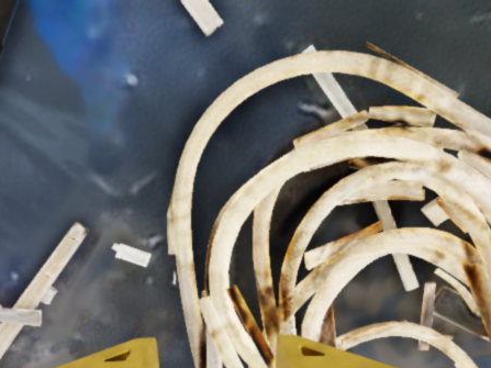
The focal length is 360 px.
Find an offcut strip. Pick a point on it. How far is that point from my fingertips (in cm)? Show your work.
Where the fingertips would meet: pixel (216, 348), depth ≈ 9.3 cm
Offcut strip: pixel (52, 266), depth ≈ 19.3 cm
Forward = object depth - fingertip depth = 19.3 - 9.3 = 10.0 cm
Right of the fingertips ≈ -9.0 cm
Down from the fingertips ≈ -0.6 cm
Total distance = √(forward² + right² + down²) = √(10.0² + (-9.0)² + (-0.6)²) = 13.5 cm
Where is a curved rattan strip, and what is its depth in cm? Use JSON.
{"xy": [397, 151], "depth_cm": 13.4}
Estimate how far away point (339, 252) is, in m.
0.166
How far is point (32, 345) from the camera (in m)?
0.210
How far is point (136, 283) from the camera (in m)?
0.201
